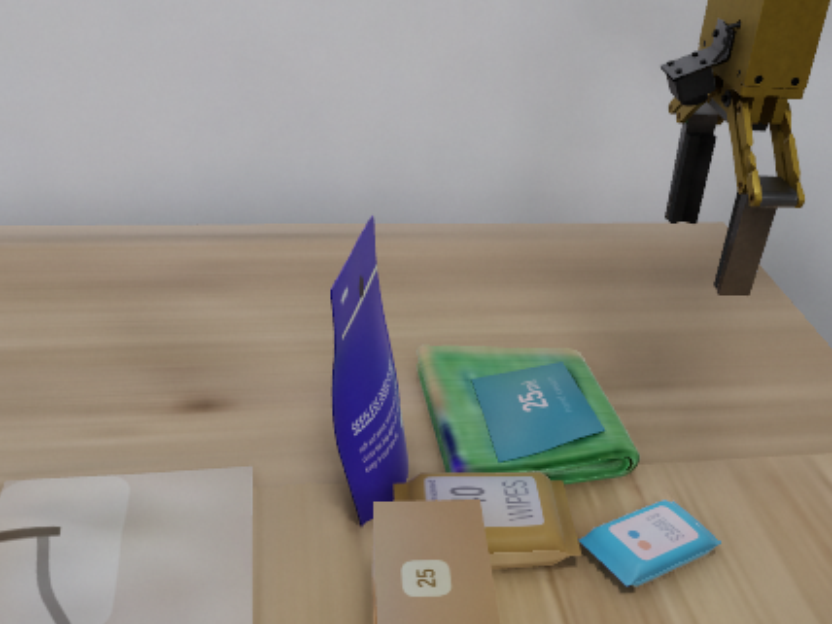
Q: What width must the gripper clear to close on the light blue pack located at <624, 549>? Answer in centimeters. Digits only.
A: 5.2
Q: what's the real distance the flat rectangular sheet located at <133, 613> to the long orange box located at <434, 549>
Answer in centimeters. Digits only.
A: 20.8
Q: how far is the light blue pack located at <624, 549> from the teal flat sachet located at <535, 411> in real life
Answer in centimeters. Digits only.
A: 15.7
